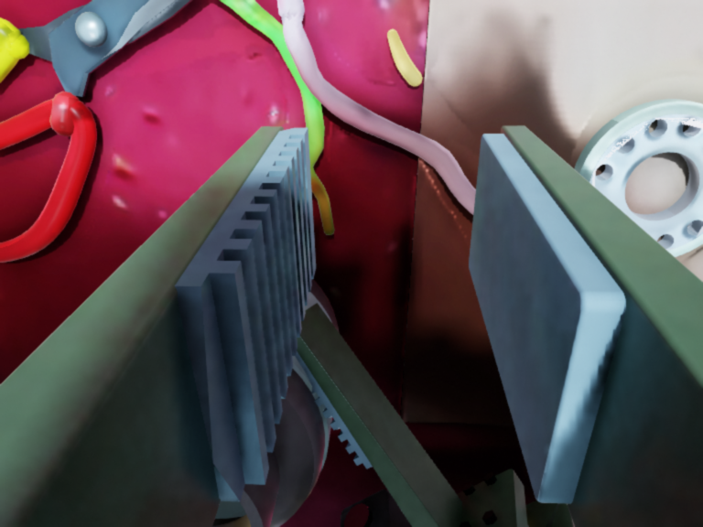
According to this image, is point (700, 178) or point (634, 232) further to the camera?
point (700, 178)

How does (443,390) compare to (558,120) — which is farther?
(443,390)

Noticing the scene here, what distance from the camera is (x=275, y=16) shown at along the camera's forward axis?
0.535ft

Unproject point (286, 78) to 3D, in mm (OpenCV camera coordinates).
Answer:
(-21, -60, 170)

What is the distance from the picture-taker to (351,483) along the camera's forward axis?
9.50 inches

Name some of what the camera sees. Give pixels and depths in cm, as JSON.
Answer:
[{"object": "bright green strand", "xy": [263, 25], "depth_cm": 15.9}, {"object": "scissors", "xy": [84, 38], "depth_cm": 16.0}, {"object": "pale pink strand", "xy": [371, 123], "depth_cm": 16.5}]

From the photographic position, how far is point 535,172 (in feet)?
0.198

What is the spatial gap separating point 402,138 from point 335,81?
29mm

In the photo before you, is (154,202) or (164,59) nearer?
(164,59)

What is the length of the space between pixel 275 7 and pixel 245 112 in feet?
0.111

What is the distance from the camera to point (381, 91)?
6.70 inches

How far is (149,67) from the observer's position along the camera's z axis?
0.172m

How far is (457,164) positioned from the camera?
170 mm

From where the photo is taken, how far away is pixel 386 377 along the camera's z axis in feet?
0.708

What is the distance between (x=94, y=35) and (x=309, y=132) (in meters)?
0.071

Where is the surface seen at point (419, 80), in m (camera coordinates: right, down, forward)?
(0.021, -0.057, 0.164)

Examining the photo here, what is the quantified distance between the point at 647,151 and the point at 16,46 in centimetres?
19.9

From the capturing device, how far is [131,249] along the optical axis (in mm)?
199
